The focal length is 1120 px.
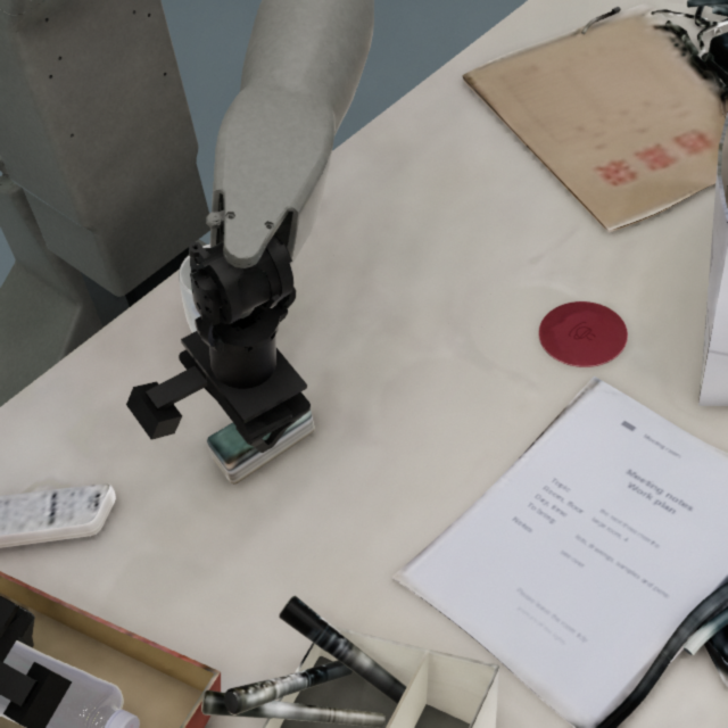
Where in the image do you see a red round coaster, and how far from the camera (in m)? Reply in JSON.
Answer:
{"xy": [560, 330], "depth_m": 1.164}

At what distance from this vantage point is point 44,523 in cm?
103.7

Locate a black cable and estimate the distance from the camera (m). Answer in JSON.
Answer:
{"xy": [614, 719], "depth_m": 0.882}

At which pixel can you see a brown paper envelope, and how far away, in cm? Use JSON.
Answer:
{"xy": [625, 71], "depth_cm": 143.7}

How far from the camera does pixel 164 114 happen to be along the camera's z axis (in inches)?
51.48

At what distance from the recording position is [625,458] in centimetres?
105.3

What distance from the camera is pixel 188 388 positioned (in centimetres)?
94.1

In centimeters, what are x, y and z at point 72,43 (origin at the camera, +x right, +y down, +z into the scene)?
(-30.3, -33.3, 116.3)

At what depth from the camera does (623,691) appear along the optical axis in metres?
0.907

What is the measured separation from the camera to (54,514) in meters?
1.043

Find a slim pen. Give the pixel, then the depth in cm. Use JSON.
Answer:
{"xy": [214, 704], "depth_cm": 83.6}

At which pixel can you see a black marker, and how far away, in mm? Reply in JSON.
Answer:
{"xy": [365, 666], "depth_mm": 882}

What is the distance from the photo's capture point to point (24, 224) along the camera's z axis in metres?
1.600

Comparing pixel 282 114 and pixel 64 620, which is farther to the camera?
pixel 64 620

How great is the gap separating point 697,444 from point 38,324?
1038 mm

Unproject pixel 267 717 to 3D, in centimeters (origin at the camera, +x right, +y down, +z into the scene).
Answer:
(-7.3, 26.8, 85.0)

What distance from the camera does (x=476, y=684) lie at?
0.841 meters

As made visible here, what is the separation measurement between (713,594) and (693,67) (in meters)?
0.773

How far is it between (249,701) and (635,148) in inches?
32.58

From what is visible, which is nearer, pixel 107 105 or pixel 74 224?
pixel 107 105

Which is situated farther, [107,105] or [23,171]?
[23,171]

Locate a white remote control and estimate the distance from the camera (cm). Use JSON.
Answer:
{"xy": [89, 518], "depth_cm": 103.7}

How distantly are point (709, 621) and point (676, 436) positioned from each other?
0.204 meters
